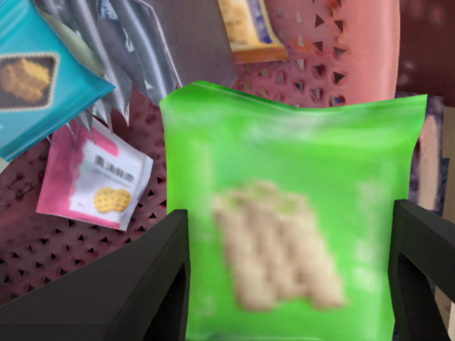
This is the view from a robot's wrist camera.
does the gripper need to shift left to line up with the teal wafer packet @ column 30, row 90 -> yes
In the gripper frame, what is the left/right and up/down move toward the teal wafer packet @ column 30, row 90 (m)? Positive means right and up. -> (-0.108, -0.028)
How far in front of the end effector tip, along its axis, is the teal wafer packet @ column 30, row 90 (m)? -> 0.146
